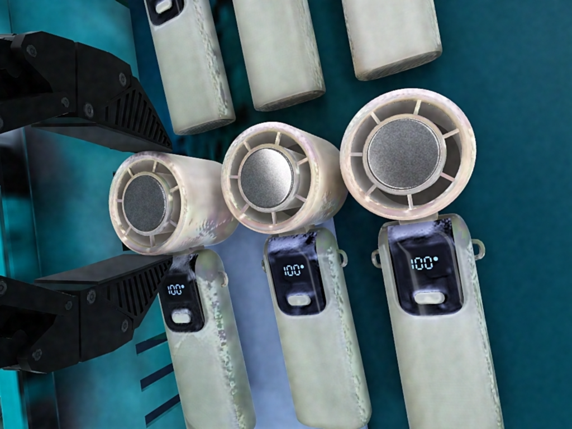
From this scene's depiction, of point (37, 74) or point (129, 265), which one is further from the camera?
point (129, 265)

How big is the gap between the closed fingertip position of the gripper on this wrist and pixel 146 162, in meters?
0.022

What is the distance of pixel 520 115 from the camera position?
0.615 feet

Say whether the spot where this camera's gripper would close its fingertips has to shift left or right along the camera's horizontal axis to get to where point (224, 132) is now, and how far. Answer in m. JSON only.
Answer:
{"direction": "right", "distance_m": 0.029}

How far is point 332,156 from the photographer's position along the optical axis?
19.5cm

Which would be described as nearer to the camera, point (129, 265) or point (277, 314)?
point (129, 265)

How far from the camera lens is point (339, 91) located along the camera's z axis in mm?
227

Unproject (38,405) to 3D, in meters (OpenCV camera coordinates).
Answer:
(-0.121, 0.093, 0.181)

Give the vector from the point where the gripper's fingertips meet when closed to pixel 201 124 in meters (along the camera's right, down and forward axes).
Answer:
(0.019, -0.051, 0.035)

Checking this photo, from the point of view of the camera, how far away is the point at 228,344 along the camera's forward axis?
20.6 centimetres

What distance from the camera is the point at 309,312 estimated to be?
19.4 cm

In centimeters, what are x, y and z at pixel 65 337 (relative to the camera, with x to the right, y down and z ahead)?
(-6.8, 3.8, 11.4)

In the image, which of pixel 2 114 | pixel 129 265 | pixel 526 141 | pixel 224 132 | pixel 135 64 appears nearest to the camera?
pixel 2 114

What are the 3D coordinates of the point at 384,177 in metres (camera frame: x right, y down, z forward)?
(0.041, -0.015, 0.157)

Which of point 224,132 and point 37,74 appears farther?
point 224,132

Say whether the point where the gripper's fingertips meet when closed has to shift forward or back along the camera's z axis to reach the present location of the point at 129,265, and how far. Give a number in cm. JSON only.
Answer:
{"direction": "back", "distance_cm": 3.4}

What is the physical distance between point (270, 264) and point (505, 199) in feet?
0.414

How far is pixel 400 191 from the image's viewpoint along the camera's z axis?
6.12 inches

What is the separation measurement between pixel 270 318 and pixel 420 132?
15.3cm

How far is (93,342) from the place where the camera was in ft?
0.422

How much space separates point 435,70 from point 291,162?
101mm

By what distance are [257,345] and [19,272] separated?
14.3cm

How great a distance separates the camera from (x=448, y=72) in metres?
0.201

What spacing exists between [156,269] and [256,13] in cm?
14.9

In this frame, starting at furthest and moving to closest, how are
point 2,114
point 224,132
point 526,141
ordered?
point 224,132 > point 526,141 > point 2,114

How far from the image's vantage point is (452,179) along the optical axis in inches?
5.83

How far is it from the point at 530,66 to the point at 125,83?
19.1cm
